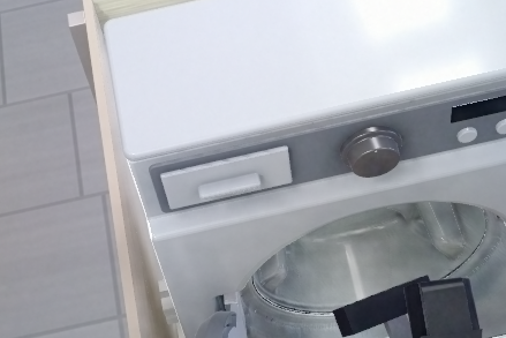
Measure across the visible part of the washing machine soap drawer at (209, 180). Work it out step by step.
Real size ≈ 10.1 cm
Endpoints: (164, 191), (290, 163)
Size in pixels = √((290 − 164)² + (191 − 163)²) = 129 px
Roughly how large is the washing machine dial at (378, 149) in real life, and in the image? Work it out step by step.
Real size ≈ 4.8 cm
Endpoints: (343, 161), (402, 142)
Size in pixels = √((402 − 343)² + (161 − 142)²) = 62 px
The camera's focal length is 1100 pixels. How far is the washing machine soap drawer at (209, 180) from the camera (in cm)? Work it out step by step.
Depth = focal length × real size / size in pixels = 1100 × 10.1 / 129 = 86.1 cm
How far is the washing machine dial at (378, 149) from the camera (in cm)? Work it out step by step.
Depth = focal length × real size / size in pixels = 1100 × 4.8 / 62 = 85.2 cm
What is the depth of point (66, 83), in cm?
264.0
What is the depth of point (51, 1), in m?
2.813
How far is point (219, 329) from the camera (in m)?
0.910
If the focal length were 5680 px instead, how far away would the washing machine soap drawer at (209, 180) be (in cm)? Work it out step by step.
Depth = focal length × real size / size in pixels = 5680 × 10.1 / 129 = 444.7 cm
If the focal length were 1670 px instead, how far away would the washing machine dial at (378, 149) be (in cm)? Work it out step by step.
Depth = focal length × real size / size in pixels = 1670 × 4.8 / 62 = 129.3 cm
